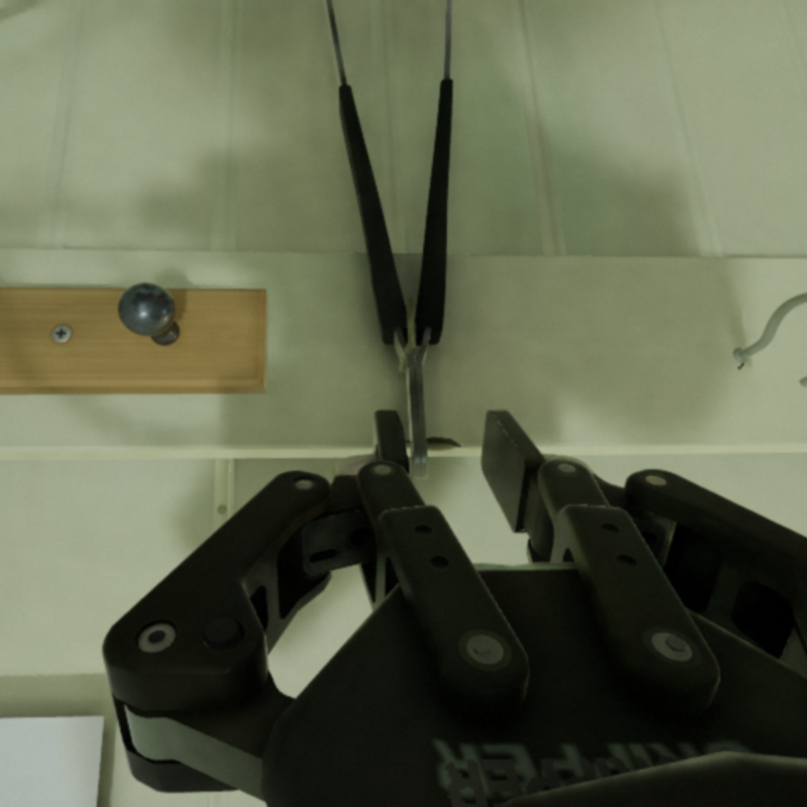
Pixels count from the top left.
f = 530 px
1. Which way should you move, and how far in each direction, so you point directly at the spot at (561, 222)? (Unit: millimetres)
Right 86 millimetres; up 58 millimetres.
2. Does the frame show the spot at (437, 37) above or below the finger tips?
Above.
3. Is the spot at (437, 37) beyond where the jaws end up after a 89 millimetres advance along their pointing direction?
Yep.
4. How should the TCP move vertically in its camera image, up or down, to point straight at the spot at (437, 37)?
Up.
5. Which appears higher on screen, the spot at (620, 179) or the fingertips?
The spot at (620, 179).
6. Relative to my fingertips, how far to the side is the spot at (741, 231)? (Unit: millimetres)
Right 185 millimetres.
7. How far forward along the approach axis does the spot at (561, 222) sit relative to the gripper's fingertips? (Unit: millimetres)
137 millimetres.
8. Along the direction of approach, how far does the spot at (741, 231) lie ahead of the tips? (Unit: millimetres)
138 millimetres.
